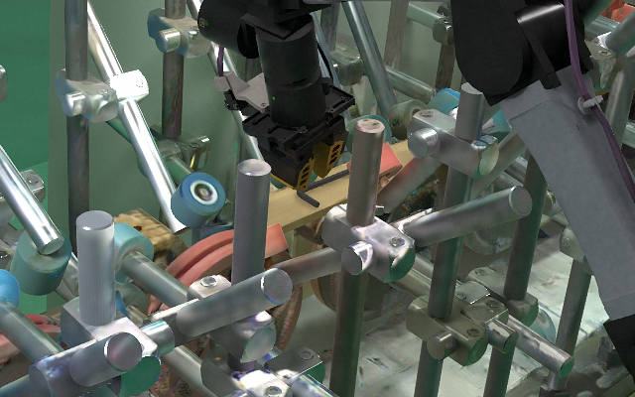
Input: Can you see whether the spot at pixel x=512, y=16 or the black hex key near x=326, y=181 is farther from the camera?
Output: The black hex key near x=326, y=181
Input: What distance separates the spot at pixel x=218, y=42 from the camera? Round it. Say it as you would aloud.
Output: One hundred ten centimetres
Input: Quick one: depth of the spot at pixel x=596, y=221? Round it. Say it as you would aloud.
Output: Eighty-six centimetres
